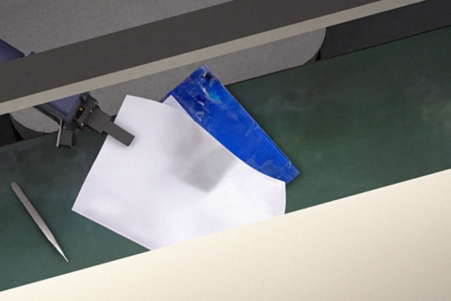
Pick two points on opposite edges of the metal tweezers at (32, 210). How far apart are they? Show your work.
Actual span ≈ 13.5 cm
Endpoints: (12, 182), (68, 261)
Apparent span = √((68 − 12)² + (261 − 182)²) = 97 px
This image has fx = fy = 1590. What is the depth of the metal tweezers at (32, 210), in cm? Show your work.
Distance = focal length × actual span / apparent span = 1590 × 13.5 / 97 = 221.3 cm
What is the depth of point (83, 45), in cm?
133.4
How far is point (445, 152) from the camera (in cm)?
219.0
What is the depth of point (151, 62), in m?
1.33
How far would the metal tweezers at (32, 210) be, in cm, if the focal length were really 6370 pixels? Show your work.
Distance = focal length × actual span / apparent span = 6370 × 13.5 / 97 = 886.5 cm
